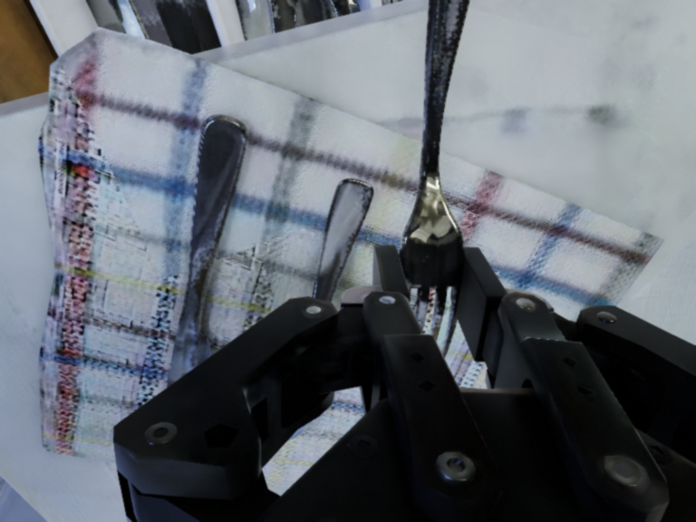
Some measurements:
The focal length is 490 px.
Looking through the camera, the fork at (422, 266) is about 6.1in away.
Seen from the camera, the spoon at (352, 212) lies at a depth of 8.9in.
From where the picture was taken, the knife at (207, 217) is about 8.6in away.
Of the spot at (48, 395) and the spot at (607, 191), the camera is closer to the spot at (607, 191).
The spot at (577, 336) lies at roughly 4.9in from the camera.
